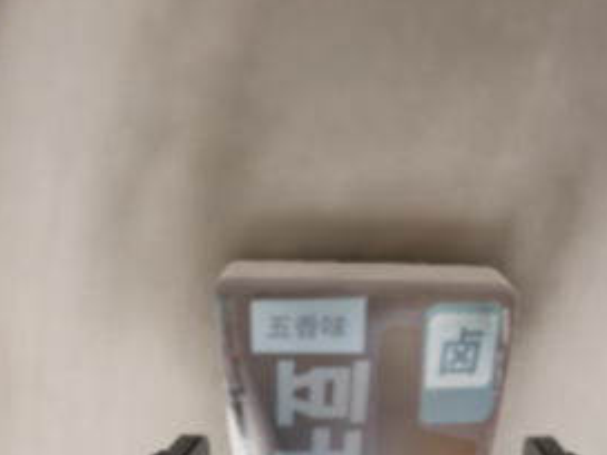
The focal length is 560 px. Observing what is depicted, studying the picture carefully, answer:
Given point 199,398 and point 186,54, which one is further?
point 199,398

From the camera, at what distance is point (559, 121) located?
0.492ft

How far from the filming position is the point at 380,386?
14.7 centimetres

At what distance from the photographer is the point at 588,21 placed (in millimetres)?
143

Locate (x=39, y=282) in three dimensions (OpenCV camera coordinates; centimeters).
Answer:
(-9.2, 1.6, 17.9)

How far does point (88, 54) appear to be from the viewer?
0.530 feet

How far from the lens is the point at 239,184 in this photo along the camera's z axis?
0.165 metres

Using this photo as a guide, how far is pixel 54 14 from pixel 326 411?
0.150 meters

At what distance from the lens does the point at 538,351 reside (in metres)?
0.165

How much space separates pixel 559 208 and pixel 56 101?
15.9cm

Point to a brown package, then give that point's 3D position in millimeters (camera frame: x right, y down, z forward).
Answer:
(360, 349), at (15, 33, 146)

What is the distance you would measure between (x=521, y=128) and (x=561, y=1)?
41 millimetres

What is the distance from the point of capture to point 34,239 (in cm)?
17.6

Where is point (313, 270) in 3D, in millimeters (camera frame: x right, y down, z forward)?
(3, 12, 157)

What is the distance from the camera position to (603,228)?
0.154m

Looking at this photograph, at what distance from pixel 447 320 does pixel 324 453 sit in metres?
0.055
